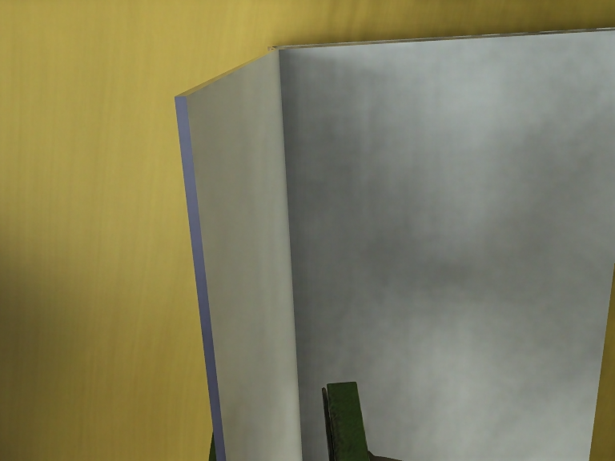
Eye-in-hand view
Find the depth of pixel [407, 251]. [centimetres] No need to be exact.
26 centimetres.
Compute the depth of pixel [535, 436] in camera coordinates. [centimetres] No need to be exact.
30 centimetres.
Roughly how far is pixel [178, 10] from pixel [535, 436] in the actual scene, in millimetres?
258 millimetres.
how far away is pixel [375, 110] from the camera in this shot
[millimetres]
237 millimetres.
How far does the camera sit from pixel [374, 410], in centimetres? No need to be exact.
28 centimetres.
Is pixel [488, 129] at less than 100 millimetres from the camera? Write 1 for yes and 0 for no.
0
